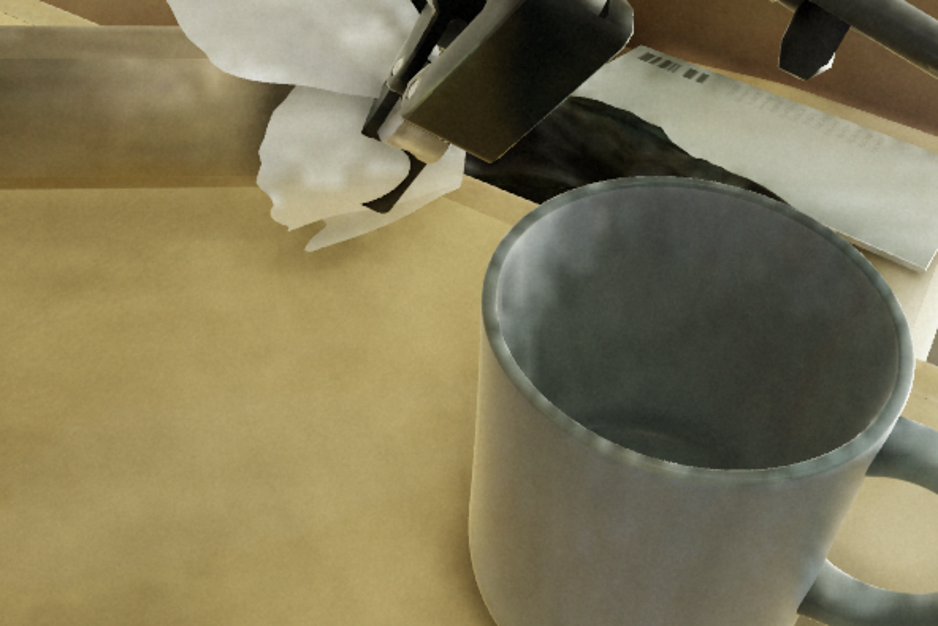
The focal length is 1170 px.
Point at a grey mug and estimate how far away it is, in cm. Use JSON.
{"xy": [758, 393], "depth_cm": 28.9}
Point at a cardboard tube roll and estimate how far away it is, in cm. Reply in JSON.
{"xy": [282, 24], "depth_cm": 30.5}
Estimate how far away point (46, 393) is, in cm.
31.4
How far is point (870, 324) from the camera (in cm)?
24.9
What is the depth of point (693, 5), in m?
1.054
